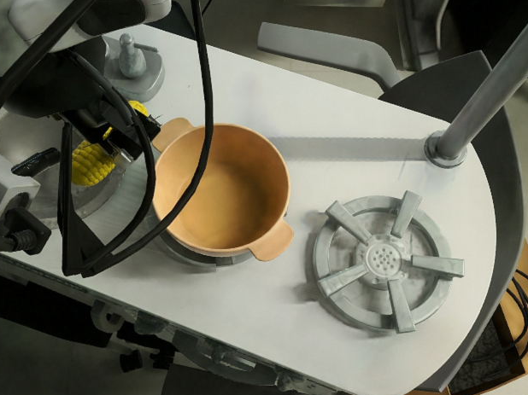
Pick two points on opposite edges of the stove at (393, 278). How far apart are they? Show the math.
Actual span ≈ 13.1 cm
Opposite edges: (344, 203), (422, 321)
Span in pixels = sqrt((422 - 344)^2 + (321 - 203)^2) = 141 px
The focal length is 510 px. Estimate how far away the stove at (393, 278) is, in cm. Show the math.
Distance = focal length * actual span / span in pixels = 510 * 13.1 / 141 = 47.4 cm
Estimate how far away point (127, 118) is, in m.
0.249
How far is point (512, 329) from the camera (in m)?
1.046
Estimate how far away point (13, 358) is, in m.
1.315
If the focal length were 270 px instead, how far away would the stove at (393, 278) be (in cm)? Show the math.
Distance = focal length * actual span / span in pixels = 270 * 13.1 / 141 = 25.1 cm
